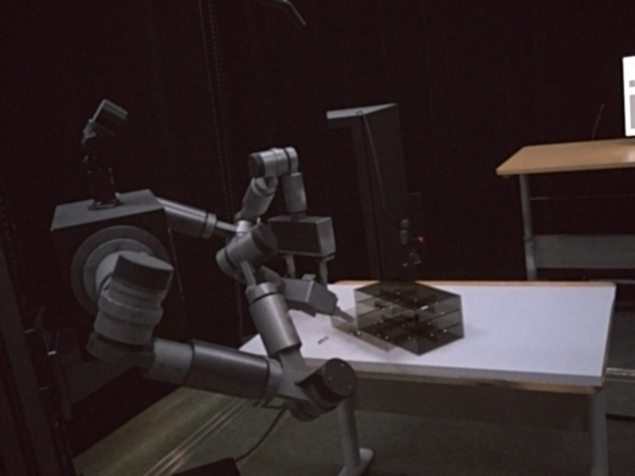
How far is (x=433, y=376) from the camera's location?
1.393 meters

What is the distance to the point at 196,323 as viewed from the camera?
264.2 centimetres

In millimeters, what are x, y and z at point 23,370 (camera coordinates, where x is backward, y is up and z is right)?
(-1156, -227, -503)

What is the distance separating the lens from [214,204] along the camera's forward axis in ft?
8.788

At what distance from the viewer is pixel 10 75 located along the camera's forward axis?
187.4 cm

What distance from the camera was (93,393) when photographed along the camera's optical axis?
2.225 metres

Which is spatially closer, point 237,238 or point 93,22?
point 237,238

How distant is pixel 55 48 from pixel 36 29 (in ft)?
0.297

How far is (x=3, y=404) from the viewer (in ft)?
3.883

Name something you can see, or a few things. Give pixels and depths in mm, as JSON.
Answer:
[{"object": "transparent brown box", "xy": [435, 328], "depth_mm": 1454}]

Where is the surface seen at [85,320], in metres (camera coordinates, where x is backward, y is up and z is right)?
(-1.104, -0.135, -0.379)

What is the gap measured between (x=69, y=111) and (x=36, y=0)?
0.330 metres

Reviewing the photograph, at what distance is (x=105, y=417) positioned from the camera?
2.279 metres

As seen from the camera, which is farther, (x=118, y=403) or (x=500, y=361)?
(x=118, y=403)

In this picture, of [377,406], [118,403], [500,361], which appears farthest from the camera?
[118,403]

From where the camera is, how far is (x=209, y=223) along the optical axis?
1625 millimetres

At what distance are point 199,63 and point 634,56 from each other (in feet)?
5.511

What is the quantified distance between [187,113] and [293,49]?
0.534 metres
